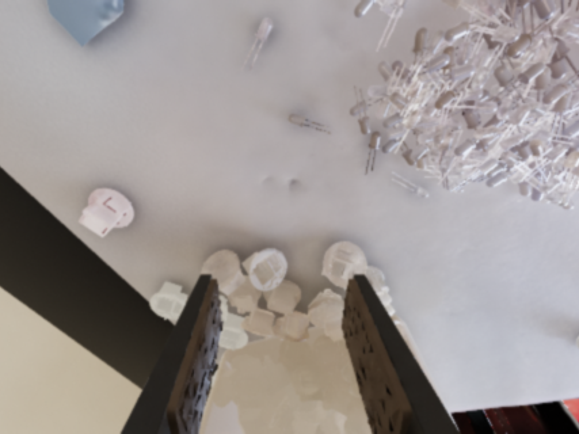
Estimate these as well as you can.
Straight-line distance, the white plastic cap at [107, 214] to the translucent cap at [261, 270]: 11 centimeters.
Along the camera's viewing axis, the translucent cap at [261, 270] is 19 centimeters out.
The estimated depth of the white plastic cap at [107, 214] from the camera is 16 centimeters.
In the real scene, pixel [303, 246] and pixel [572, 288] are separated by 19 centimeters, point to point.
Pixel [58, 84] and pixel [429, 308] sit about 29 centimeters from each other.
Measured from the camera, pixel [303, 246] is 19 centimeters away.
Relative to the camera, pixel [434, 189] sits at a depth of 16 centimeters.
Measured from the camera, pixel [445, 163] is 14 centimeters away.
